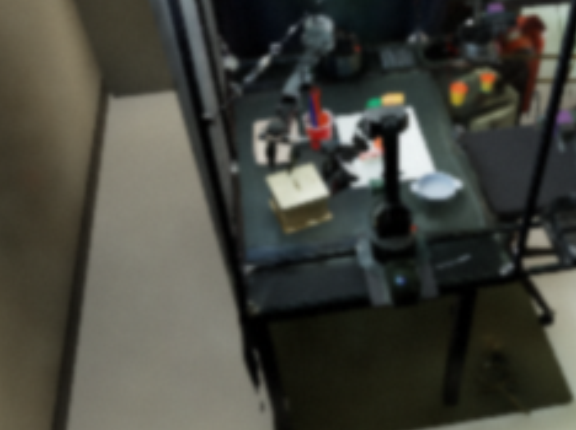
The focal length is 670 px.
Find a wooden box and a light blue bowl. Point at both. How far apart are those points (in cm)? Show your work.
Wooden box: pixel (299, 195), depth ≈ 194.1 cm
Light blue bowl: pixel (434, 187), depth ≈ 210.5 cm
Difference in the image plane ≈ 41.3 cm
Depth difference = 210.5 - 194.1 = 16.4 cm
Total distance = √(difference in the image plane² + depth difference²) = √(41.3² + 16.4²) = 44.4 cm
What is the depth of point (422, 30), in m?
2.640
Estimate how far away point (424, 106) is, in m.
2.384
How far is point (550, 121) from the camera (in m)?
1.450
